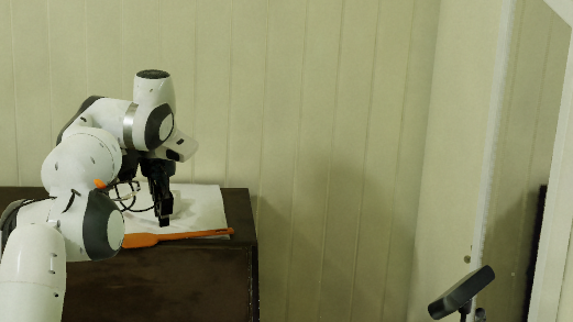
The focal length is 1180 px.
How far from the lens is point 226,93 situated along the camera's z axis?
278.6 centimetres

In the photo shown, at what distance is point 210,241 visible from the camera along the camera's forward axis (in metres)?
2.62

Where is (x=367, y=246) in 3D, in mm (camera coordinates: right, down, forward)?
(207, 218, 3011)

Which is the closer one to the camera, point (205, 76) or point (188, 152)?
point (188, 152)

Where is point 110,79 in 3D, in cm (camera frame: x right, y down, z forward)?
(-40.9, -18.9, 273.8)

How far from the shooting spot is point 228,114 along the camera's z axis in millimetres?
2812

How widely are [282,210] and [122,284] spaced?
53.7 centimetres

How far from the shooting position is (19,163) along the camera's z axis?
2.81 metres

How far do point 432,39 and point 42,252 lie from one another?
1.24m

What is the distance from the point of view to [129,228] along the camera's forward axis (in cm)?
265.1

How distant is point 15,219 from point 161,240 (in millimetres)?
652

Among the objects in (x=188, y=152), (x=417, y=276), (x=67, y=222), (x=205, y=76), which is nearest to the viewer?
(x=67, y=222)

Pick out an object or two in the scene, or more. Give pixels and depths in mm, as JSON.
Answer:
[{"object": "orange spatula", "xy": [153, 240], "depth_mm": 2590}]

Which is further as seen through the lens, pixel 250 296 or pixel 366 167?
pixel 366 167

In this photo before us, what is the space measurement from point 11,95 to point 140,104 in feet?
1.77

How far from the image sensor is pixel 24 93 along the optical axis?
2.73 meters

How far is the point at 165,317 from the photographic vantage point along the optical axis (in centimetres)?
254.1

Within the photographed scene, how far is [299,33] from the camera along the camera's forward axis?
274.1 cm
